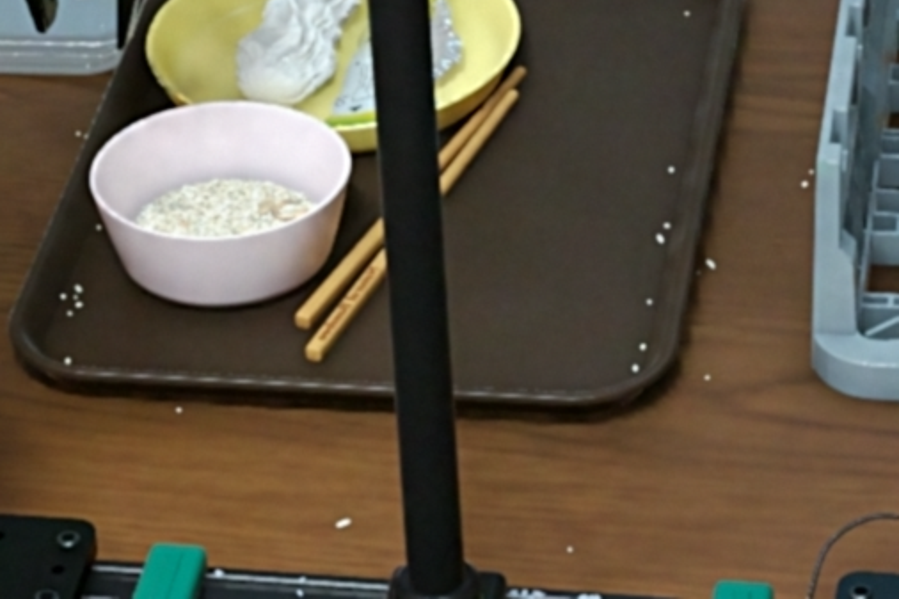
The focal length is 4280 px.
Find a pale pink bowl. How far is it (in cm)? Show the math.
Location: (222, 144)
Opposite edges: (98, 204), (342, 204)
Apparent size = 342 − 98 = 244 px
Physical size ≈ 11.0 cm
Depth = focal length × physical size ÷ apparent size = 4280 × 11.0 ÷ 244 = 193.0 cm
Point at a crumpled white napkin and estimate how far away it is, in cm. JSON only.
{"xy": [317, 16], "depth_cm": 211.7}
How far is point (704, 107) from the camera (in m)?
2.050
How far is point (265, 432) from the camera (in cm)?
186.0
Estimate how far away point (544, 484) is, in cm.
181.5
